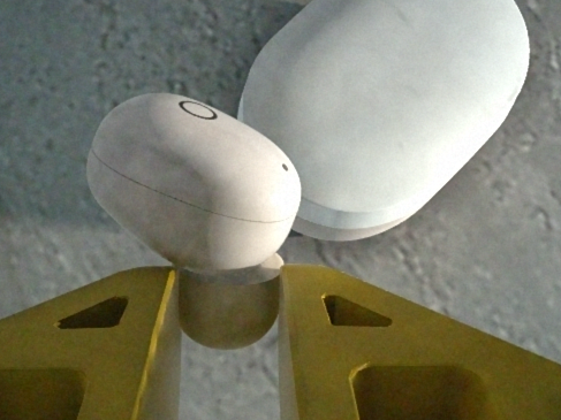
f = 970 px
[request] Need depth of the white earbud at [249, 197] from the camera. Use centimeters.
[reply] 8.9 cm
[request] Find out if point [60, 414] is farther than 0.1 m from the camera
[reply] no
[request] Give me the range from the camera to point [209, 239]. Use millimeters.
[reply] 90 mm
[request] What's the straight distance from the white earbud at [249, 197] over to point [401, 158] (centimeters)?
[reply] 8.2 cm
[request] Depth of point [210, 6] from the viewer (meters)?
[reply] 0.204 m
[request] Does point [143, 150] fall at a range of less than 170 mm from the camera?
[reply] yes
